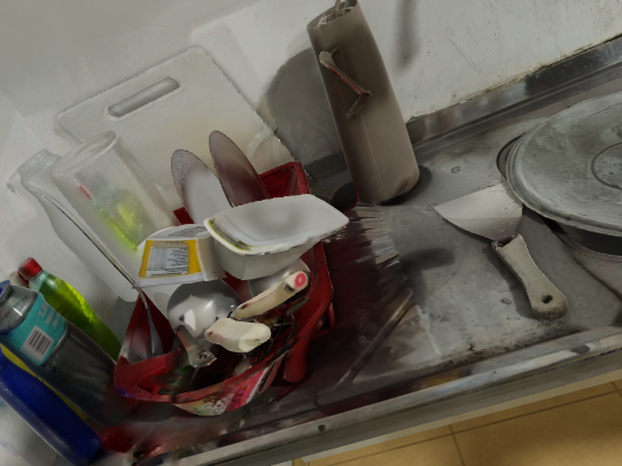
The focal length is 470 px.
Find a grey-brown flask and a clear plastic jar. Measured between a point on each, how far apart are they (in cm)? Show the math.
Grey-brown flask: at (373, 132), depth ~ 68.5 cm
Clear plastic jar: at (123, 183), depth ~ 57.5 cm
Gap in the image plane ~ 33.8 cm
Depth gap = 68.5 - 57.5 = 11.0 cm
Straight-line distance = sqrt(gap in the image plane**2 + depth gap**2) = sqrt(33.8**2 + 11.0**2) = 35.5 cm
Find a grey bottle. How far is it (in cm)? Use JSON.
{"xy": [77, 364], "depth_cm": 56.4}
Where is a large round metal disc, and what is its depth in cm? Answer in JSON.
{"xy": [613, 156], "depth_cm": 63.8}
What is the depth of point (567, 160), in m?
0.661
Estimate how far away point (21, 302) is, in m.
0.521
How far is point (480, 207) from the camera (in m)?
0.644
